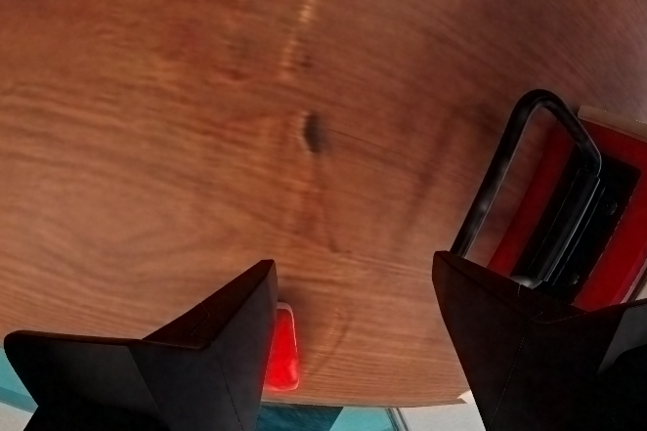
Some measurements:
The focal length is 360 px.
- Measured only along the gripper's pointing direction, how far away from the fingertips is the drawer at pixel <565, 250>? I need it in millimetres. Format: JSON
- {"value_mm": 33}
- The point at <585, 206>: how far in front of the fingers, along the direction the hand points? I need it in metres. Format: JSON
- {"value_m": 0.033}
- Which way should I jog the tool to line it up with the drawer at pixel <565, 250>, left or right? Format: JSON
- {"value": "right"}
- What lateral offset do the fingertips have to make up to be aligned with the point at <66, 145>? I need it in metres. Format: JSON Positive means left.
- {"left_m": 0.123}
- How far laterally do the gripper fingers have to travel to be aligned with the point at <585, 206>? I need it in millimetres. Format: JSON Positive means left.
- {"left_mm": -114}
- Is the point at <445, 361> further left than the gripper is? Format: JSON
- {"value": false}
